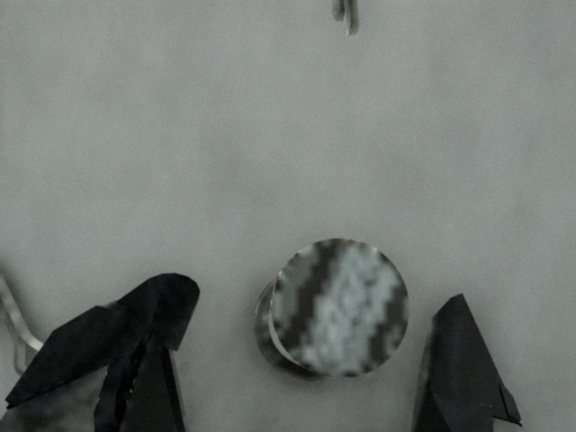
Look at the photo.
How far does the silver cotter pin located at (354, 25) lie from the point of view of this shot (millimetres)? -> 106 mm
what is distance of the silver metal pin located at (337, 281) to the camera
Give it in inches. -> 3.8 in
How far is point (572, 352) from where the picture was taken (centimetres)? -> 16.0 cm
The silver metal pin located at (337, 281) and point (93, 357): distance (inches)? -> 1.4 in
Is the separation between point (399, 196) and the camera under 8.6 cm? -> No
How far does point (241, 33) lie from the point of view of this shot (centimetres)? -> 17.3 cm
